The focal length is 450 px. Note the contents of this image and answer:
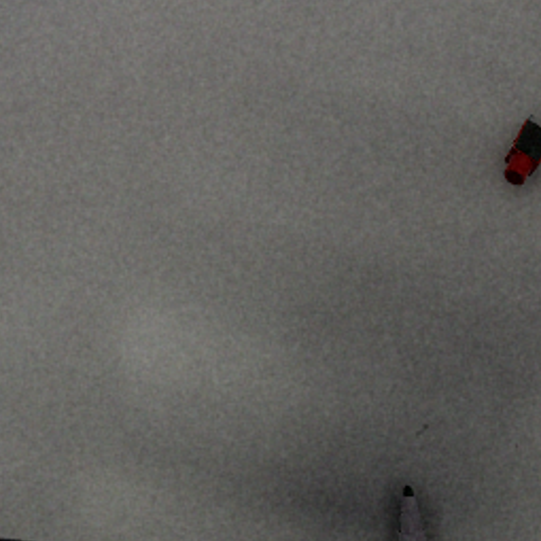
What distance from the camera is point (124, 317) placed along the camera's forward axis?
17.1 cm

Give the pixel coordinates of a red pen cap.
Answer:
(518, 155)

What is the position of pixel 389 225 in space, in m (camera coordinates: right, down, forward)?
(0.046, -0.018, 0.173)

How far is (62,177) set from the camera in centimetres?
20.0

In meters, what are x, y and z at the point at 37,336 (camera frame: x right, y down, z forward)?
(-0.099, 0.024, 0.172)

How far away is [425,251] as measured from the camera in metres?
0.168

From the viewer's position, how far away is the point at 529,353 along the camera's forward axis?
0.490ft

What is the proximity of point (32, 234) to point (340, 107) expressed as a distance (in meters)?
0.151

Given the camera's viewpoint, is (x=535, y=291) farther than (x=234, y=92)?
No

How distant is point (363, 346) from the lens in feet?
0.514

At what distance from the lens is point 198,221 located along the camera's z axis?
0.597 ft

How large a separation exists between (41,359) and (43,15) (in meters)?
0.248

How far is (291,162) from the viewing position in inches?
7.40

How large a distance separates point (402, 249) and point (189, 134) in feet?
0.351

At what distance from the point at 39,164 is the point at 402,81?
0.181 meters

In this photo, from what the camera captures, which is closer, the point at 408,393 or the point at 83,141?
the point at 408,393

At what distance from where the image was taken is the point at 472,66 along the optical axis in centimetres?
20.3

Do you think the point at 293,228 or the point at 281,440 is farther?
the point at 293,228
